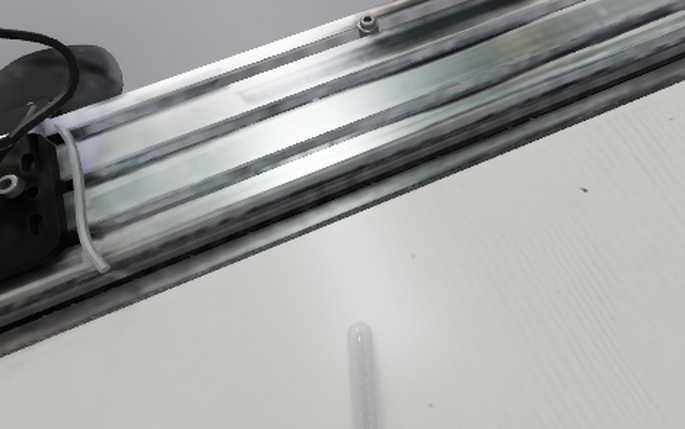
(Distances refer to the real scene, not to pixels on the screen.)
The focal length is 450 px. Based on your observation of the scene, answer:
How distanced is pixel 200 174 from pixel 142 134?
4.2cm

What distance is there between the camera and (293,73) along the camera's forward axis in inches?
9.94

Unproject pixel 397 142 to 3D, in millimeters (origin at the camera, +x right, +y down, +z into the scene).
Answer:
(33, -38, 228)

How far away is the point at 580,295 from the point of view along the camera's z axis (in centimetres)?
19.3

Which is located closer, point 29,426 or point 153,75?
point 29,426

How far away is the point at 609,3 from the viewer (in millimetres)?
236

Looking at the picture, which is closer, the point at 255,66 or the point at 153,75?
the point at 255,66

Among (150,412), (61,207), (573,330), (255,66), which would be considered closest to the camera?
(573,330)

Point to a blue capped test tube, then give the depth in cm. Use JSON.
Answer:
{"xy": [357, 345], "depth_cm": 19.3}

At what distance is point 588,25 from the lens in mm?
233

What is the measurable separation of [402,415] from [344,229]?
0.291 feet

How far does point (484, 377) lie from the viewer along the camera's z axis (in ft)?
0.619

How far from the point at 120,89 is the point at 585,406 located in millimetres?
296

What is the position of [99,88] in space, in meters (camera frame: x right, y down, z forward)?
(-0.135, -0.075, 0.288)

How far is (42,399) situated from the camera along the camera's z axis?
8.70 inches

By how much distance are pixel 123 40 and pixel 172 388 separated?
21.4cm

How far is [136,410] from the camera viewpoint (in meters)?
0.212

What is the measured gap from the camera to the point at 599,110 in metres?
0.249
